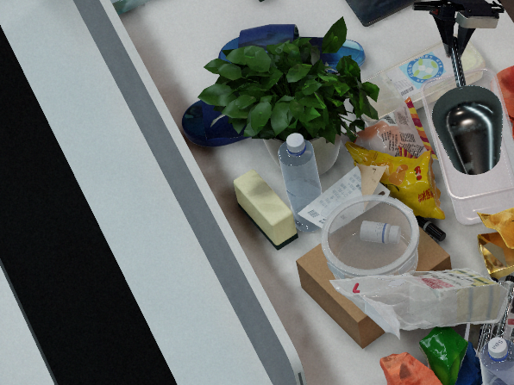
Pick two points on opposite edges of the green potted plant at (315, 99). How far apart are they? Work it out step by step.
Real size ≈ 25.7 cm
Endpoints: (230, 123), (373, 84)
Size in pixels = √((373 − 230)² + (123 − 84)²) = 148 px
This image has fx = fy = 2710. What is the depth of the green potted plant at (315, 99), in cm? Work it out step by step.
Depth = focal length × real size ÷ size in pixels = 2710 × 25.7 ÷ 148 = 470.6 cm
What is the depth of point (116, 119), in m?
4.900
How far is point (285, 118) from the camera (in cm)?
462.2
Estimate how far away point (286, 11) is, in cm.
502.2
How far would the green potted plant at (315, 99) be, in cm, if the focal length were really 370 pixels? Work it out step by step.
Depth = focal length × real size ÷ size in pixels = 370 × 25.7 ÷ 148 = 64.2 cm
